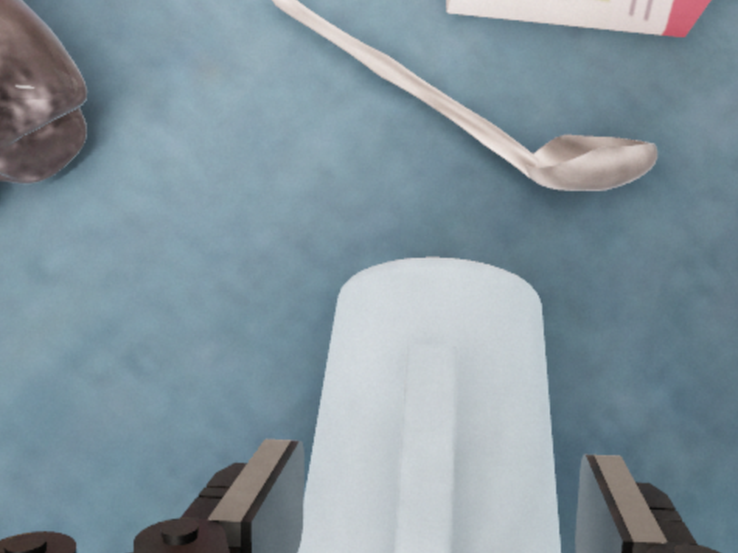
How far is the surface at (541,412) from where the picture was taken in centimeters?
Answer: Around 22.3 centimeters.
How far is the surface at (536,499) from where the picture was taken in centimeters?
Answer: Around 20.8 centimeters.
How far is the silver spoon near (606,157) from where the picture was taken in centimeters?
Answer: Around 28.0 centimeters.
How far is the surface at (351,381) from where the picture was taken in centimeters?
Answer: Around 22.2 centimeters.
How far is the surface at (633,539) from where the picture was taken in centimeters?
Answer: Around 11.3 centimeters.
